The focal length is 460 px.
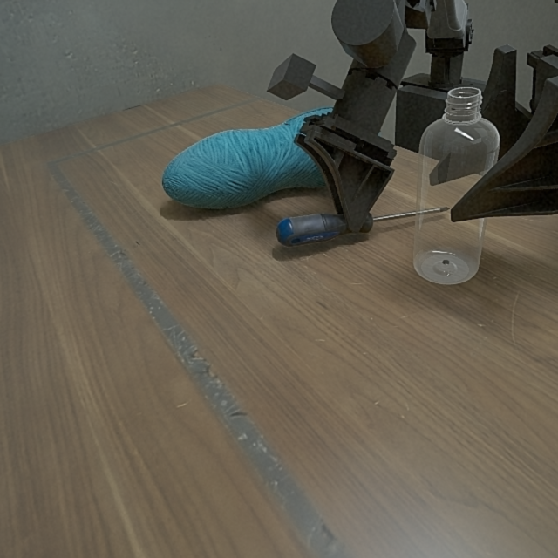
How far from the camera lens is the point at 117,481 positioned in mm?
330

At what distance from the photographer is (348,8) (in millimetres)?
409

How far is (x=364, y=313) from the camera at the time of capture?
17.30 inches

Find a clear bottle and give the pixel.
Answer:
(457, 135)

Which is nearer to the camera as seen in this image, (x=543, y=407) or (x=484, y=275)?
(x=543, y=407)

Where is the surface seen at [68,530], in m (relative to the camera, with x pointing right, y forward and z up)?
(-0.141, 0.306, -0.169)

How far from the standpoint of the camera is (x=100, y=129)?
101.5cm

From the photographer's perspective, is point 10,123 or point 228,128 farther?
point 10,123

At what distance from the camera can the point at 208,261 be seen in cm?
54.3

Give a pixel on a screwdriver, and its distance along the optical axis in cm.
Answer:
(296, 233), 50.5 cm

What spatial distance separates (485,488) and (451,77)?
34.20 inches

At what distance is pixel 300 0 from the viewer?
1231 millimetres

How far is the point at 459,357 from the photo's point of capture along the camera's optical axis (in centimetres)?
38.3

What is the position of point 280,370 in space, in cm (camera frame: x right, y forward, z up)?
(0.1, 39.5, -8.0)

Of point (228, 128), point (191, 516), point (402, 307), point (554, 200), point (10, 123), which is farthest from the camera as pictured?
point (10, 123)

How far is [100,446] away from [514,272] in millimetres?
416

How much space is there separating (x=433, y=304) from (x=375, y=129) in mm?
195

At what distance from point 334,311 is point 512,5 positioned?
70.09 inches

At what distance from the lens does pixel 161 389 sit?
0.395m
